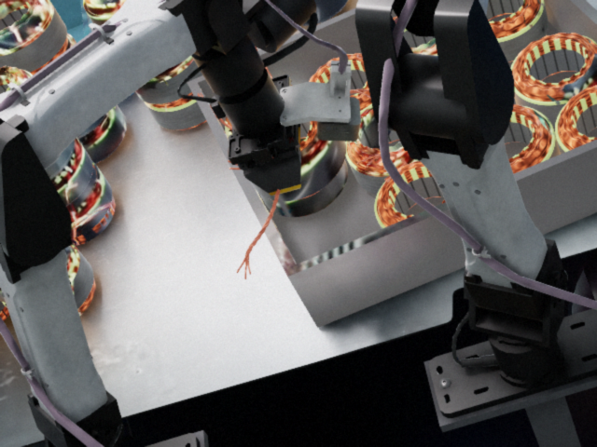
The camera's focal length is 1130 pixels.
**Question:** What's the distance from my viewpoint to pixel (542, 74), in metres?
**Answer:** 1.36

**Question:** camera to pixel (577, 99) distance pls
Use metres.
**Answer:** 1.26

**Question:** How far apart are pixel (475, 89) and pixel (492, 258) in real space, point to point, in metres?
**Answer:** 0.22

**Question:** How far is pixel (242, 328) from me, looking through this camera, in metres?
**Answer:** 1.32

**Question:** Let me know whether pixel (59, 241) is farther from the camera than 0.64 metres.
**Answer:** Yes.

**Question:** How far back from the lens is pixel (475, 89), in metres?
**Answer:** 0.81

